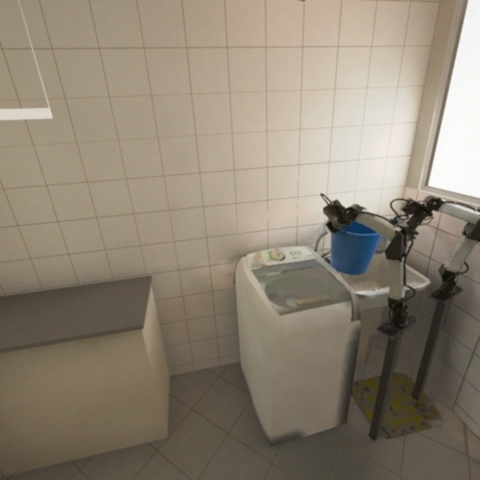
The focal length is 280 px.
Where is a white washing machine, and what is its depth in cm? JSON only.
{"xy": [313, 345], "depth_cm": 137.6}
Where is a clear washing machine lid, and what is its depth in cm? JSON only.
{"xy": [299, 284], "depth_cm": 148.3}
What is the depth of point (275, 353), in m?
1.332
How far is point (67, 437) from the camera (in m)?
1.543
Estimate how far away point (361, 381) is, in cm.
199.6
